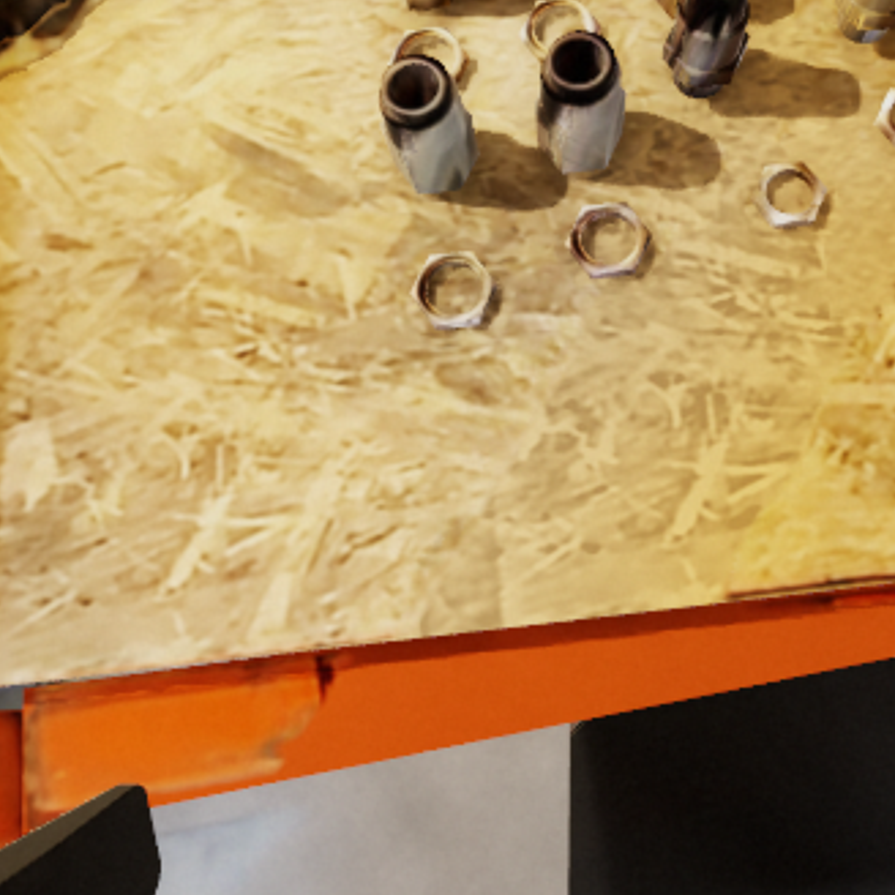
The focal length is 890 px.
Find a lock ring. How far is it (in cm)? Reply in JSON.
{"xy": [819, 186], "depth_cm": 30.0}
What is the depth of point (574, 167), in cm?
30.4
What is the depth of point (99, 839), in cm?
9.4
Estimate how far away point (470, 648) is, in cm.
28.8
